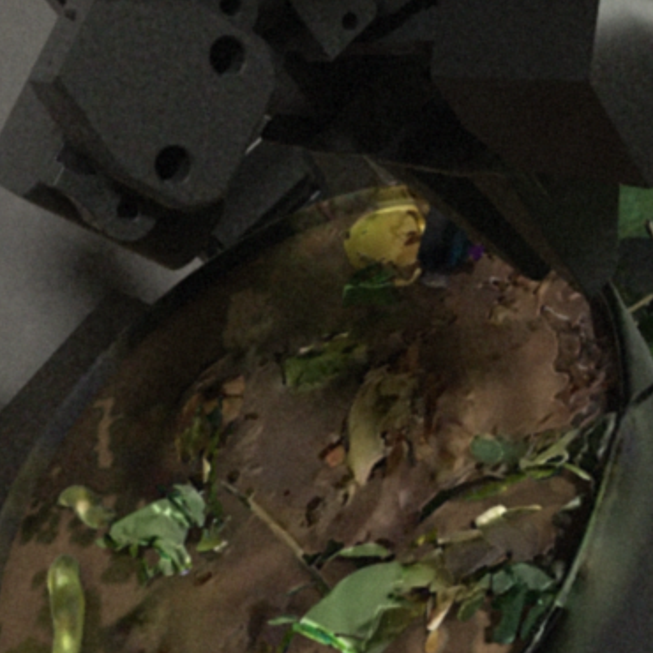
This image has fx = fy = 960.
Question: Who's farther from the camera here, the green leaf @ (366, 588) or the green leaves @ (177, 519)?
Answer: the green leaves

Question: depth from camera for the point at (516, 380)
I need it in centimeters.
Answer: 31.3 centimeters

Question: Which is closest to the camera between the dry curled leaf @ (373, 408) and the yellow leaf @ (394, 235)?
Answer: the dry curled leaf

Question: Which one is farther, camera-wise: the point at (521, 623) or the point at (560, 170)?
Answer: the point at (521, 623)

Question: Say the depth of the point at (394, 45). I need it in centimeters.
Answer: 17.6 centimeters

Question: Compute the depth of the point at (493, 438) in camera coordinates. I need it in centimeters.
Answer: 30.0 centimeters

